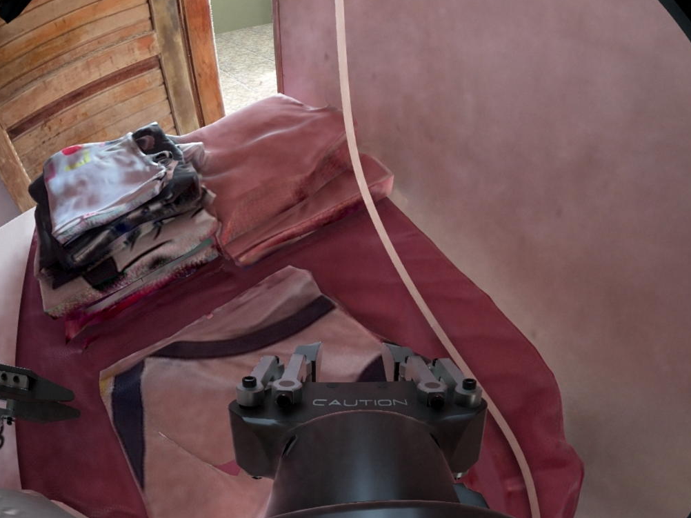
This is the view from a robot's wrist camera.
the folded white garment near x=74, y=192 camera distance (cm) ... 28.0
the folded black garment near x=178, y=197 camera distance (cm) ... 29.1
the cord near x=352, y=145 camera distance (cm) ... 25.0
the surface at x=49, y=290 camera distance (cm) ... 23.3
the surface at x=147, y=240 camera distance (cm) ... 27.8
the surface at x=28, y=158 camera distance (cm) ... 80.9
